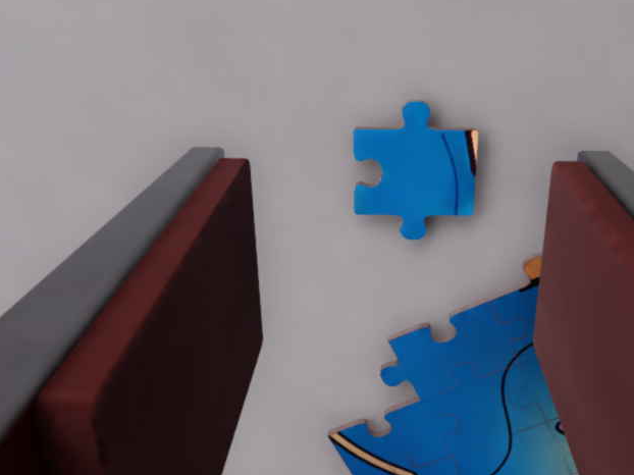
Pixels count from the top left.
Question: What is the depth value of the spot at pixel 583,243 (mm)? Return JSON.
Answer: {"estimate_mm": 58}

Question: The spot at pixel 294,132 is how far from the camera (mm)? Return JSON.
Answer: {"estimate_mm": 111}

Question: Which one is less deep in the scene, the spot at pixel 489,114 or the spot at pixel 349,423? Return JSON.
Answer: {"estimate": "spot at pixel 489,114"}

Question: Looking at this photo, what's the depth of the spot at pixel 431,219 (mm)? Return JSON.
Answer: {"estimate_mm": 115}

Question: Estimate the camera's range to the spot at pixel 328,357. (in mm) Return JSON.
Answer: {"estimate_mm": 129}

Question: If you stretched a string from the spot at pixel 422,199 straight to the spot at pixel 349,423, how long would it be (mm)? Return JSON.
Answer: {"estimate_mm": 50}

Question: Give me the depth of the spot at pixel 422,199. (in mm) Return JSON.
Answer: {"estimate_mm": 111}

